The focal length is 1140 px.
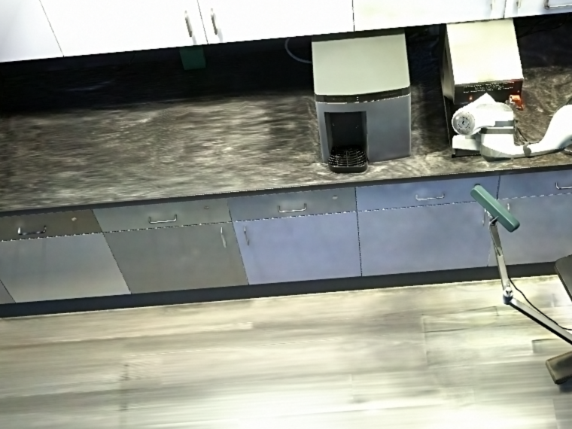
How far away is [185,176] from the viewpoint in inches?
159.00

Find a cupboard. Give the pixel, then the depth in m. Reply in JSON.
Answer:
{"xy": [169, 261], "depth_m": 4.416}

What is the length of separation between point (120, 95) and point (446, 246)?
1.38m

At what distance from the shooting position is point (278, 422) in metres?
4.46

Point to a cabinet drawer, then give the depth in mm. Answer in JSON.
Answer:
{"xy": [530, 181], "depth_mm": 4017}

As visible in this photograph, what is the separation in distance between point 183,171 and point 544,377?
1.64 m

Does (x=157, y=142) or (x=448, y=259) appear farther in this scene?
(x=448, y=259)

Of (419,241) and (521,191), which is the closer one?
(521,191)

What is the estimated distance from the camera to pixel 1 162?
13.588ft

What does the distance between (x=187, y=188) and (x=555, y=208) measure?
4.456ft

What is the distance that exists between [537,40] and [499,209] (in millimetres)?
1086

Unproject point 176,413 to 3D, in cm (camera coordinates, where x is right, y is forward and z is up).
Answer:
(-43.4, 451.4, -79.0)

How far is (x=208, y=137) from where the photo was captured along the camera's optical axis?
4113 mm

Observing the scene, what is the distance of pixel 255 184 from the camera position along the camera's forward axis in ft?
13.11

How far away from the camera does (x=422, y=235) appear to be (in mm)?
4326

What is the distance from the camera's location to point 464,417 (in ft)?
14.45

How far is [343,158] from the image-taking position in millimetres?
3970

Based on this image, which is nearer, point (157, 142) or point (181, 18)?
point (181, 18)

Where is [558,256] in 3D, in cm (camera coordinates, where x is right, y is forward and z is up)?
(108.0, 451.7, -16.6)
